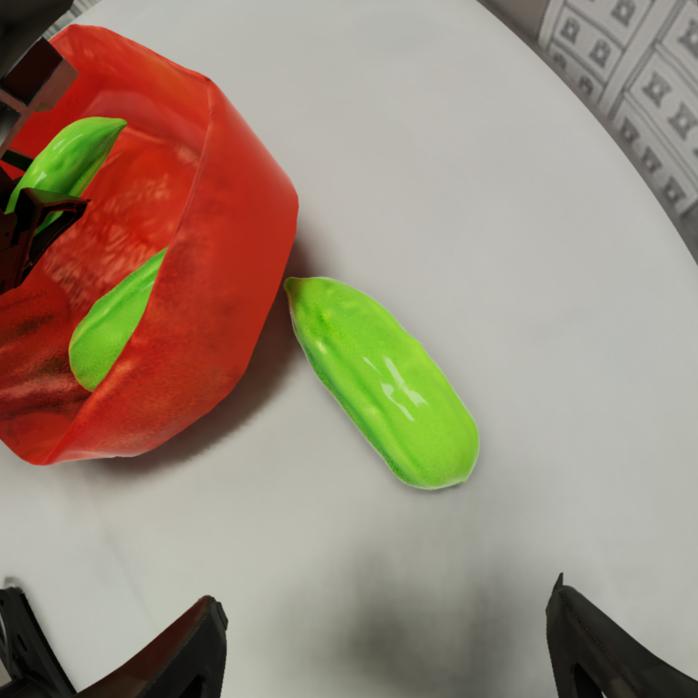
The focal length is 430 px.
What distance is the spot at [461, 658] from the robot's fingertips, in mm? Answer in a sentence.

The Euclidean distance from the gripper fingertips to the spot at [461, 658] is 151 mm.

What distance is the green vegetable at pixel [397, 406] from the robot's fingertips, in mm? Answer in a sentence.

The Euclidean distance from the gripper fingertips to the green vegetable at pixel [397, 406] is 93 mm.

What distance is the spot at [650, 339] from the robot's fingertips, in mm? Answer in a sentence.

The Euclidean distance from the gripper fingertips to the spot at [650, 339] is 208 mm.

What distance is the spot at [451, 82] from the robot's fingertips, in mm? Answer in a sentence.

The Euclidean distance from the gripper fingertips to the spot at [451, 82] is 300 mm.

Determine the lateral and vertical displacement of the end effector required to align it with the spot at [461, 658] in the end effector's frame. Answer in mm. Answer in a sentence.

The alignment correction needed for the spot at [461, 658] in the tool frame is 40 mm to the right and 131 mm down.

